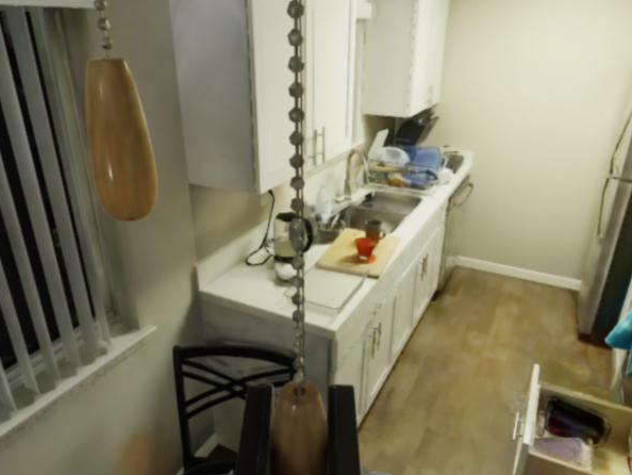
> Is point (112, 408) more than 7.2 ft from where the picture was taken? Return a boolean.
false
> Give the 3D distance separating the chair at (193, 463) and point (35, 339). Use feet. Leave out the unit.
2.4
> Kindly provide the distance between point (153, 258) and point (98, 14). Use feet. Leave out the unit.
2.7
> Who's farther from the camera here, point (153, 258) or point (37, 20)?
point (153, 258)
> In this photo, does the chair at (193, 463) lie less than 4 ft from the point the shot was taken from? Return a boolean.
false
